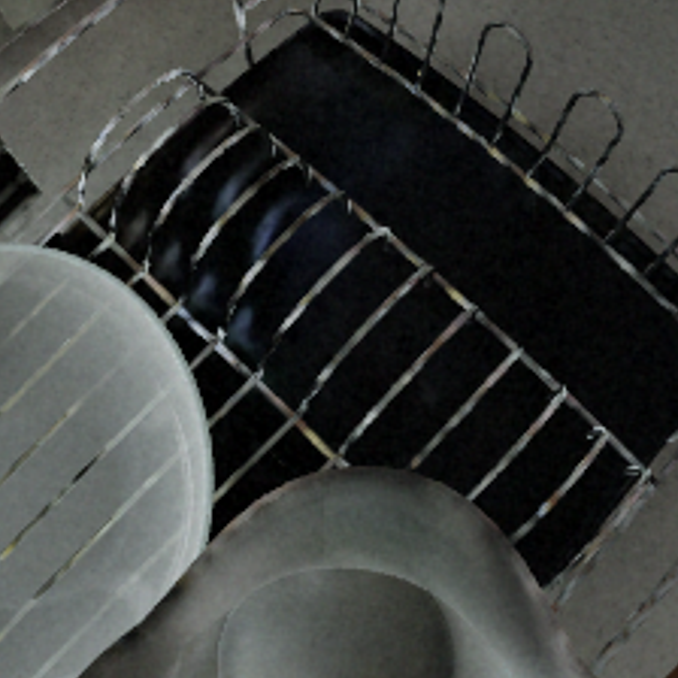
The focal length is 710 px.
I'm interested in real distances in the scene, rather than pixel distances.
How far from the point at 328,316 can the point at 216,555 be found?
0.29 m

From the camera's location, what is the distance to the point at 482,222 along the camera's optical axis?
37.1 centimetres

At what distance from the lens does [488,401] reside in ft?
1.13

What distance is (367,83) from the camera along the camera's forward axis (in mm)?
397

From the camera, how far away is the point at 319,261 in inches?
14.38

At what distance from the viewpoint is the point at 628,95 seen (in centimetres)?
45.7

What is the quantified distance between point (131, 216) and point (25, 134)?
151mm

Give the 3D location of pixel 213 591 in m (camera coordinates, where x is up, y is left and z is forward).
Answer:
(-0.029, 0.015, 0.079)

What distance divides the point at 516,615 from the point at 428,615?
6.19 inches

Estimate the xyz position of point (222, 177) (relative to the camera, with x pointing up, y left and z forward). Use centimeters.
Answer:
(8.9, 6.3, 38.0)

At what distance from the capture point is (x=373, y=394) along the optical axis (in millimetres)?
346

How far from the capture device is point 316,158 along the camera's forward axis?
38.2cm

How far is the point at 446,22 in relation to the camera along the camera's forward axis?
1.551 feet
